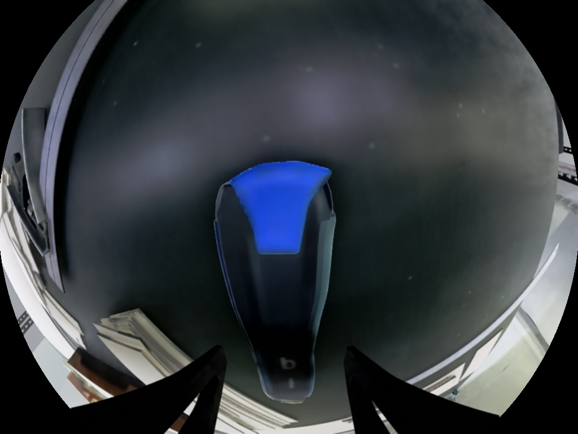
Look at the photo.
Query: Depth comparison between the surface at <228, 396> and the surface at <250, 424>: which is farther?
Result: the surface at <250, 424>
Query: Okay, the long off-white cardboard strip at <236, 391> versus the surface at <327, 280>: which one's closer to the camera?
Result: the surface at <327, 280>
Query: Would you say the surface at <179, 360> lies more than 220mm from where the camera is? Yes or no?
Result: no
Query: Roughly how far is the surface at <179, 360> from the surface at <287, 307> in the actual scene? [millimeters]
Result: around 117mm
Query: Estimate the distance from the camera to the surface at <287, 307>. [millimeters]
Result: around 65mm
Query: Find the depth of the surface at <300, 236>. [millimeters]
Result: around 55mm
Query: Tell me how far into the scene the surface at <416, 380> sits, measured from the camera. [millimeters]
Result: around 136mm
